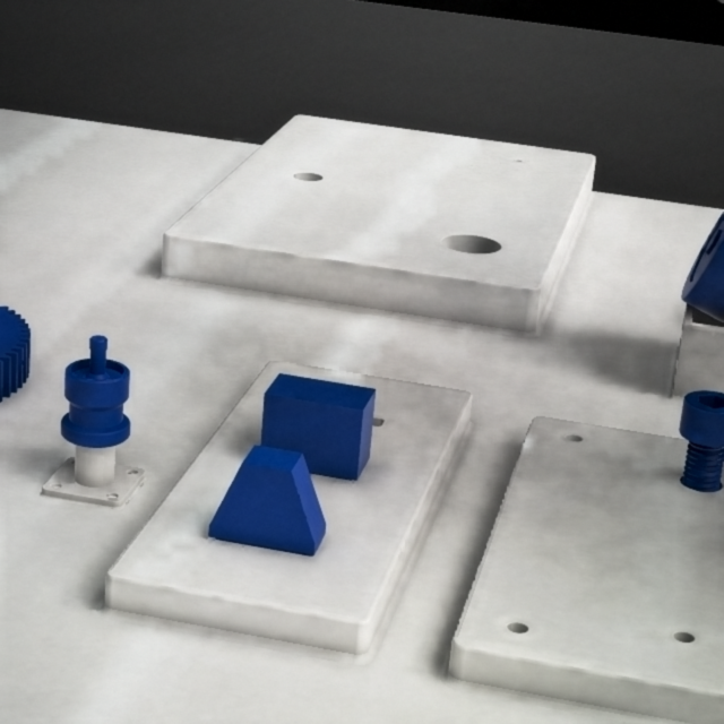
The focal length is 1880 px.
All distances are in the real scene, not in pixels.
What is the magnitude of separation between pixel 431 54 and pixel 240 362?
0.42 m

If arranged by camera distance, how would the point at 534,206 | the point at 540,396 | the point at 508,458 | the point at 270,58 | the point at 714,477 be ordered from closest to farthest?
the point at 714,477 < the point at 508,458 < the point at 540,396 < the point at 534,206 < the point at 270,58

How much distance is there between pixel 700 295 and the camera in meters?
0.47

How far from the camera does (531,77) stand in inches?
32.64

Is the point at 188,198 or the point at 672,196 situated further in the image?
the point at 672,196

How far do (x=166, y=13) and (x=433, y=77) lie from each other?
154 mm

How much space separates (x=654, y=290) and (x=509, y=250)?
50mm

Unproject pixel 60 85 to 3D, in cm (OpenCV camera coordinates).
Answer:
(-12.0, -11.0, 74.5)

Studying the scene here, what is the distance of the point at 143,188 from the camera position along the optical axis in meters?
0.60

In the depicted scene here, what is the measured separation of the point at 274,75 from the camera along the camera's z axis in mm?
792

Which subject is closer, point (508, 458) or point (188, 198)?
point (508, 458)

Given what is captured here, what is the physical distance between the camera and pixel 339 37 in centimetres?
87.4

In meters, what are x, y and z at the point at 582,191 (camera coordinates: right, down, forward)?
(0.069, -0.054, 0.593)

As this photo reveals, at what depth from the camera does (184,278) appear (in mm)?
518

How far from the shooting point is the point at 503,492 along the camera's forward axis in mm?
410

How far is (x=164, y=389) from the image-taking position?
0.45 meters

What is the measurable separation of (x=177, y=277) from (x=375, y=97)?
0.27 metres
